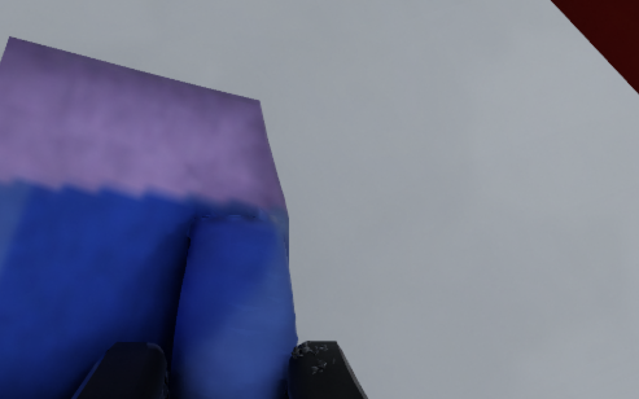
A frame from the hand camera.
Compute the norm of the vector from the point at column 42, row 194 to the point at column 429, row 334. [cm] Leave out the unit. 17.2
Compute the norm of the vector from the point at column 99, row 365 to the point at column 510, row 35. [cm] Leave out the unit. 22.9
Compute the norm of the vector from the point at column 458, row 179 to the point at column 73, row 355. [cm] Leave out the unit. 18.7
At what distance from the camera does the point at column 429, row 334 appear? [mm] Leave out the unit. 257
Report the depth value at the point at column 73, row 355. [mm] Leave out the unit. 100
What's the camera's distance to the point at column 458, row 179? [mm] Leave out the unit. 275
